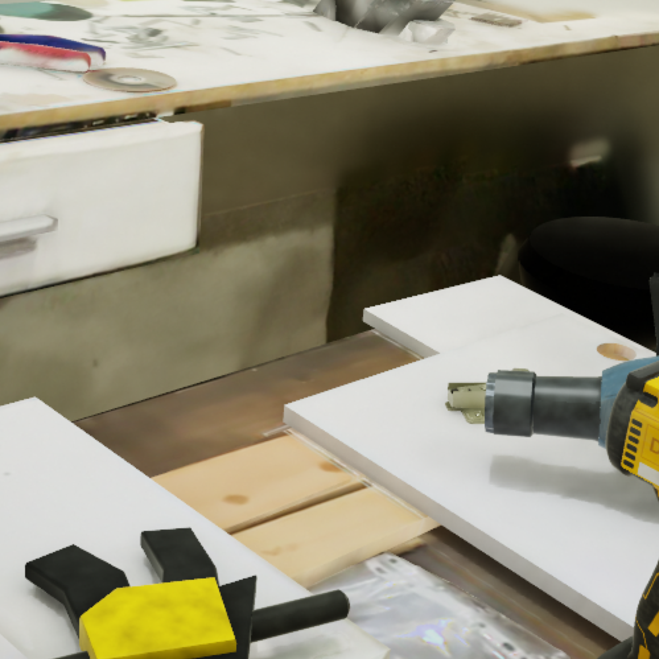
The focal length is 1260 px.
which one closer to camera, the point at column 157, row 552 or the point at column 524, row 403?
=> The point at column 157, row 552.
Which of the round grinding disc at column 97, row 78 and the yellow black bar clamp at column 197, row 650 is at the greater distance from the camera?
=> The round grinding disc.
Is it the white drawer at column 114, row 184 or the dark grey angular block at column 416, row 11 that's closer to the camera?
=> The white drawer.
